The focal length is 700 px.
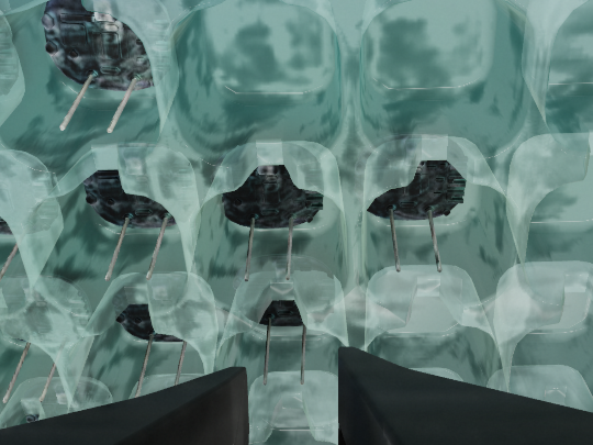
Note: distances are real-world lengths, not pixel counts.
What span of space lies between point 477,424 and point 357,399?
0.069 ft

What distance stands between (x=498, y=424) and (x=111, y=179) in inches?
4.78

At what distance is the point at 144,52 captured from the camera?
137mm

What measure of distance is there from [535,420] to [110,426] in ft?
0.12

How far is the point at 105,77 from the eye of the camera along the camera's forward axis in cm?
14.0

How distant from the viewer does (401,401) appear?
5.4cm

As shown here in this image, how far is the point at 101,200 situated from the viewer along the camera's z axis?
15.5 centimetres

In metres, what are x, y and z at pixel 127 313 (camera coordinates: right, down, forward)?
(-0.041, 0.022, 0.171)

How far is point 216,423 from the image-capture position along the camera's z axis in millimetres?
87

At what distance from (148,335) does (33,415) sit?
1.76 inches

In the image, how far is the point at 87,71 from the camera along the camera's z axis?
14.0 cm

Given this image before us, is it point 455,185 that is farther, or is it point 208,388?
point 455,185

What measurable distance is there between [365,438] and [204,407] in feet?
0.10

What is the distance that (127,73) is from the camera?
14.0 centimetres

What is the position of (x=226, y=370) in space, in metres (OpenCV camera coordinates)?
(-0.010, 0.022, 0.104)

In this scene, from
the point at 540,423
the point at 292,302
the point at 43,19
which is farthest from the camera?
the point at 292,302

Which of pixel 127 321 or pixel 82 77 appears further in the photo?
pixel 127 321

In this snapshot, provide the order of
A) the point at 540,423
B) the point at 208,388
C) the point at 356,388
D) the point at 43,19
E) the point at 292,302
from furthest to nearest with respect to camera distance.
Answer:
the point at 292,302 > the point at 43,19 > the point at 208,388 > the point at 356,388 > the point at 540,423

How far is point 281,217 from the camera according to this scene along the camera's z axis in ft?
0.51

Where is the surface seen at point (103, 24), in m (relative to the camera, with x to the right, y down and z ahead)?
(-0.036, -0.037, 0.135)

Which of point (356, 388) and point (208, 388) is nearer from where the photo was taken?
point (356, 388)

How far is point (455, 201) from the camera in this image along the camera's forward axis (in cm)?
14.9

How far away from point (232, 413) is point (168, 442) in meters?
0.03
